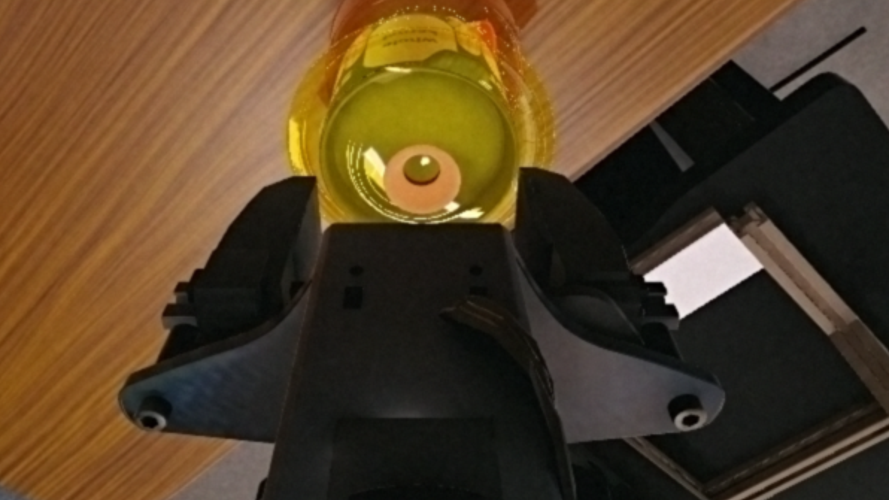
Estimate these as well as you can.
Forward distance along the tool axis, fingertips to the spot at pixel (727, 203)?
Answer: 0.178 metres.
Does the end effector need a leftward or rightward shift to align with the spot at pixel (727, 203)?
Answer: Right.
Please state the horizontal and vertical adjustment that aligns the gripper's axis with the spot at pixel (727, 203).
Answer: 0.181 metres right, 0.111 metres down.
